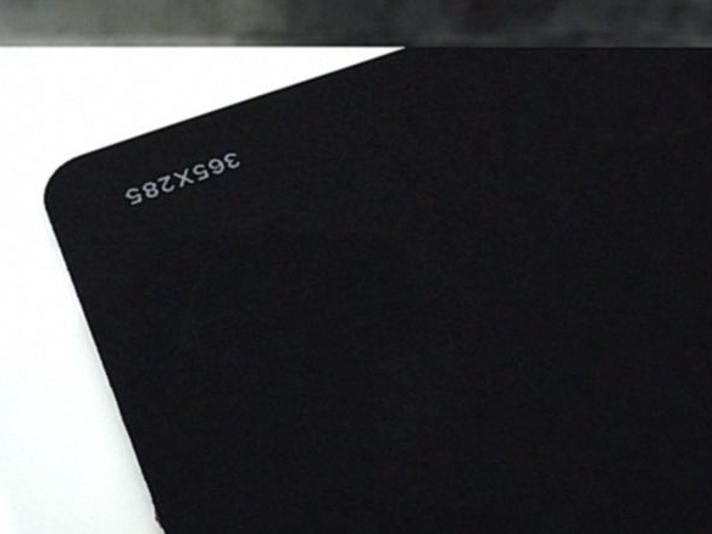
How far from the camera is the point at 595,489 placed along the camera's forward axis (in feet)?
0.428

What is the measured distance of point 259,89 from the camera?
192 mm

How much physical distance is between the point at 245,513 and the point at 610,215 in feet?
0.451

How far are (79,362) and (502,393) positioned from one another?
0.372 feet

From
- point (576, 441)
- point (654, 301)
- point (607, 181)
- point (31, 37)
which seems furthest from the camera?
point (607, 181)

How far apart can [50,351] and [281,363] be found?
0.064m

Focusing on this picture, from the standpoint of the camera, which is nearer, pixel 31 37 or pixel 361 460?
pixel 31 37

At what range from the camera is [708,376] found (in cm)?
15.1

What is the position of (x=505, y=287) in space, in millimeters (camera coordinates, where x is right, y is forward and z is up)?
(41, 157, -7)

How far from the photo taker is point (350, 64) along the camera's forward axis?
8.03 inches

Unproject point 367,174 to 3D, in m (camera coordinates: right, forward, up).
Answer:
(0.002, 0.172, 0.027)

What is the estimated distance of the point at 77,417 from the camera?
0.125 meters

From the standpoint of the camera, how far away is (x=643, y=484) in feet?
0.436

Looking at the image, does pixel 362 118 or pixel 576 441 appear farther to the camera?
pixel 362 118

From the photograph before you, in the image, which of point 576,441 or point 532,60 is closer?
point 576,441

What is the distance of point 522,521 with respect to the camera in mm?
124

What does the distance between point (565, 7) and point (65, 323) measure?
0.493 ft

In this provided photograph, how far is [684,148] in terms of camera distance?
0.635 ft

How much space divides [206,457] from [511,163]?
0.129 meters

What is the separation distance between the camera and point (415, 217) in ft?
0.544

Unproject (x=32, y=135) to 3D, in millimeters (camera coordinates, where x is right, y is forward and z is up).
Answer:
(-108, 170, 43)

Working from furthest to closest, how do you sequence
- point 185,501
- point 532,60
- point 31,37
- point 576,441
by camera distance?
1. point 532,60
2. point 576,441
3. point 185,501
4. point 31,37

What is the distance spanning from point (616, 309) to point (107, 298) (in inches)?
5.56
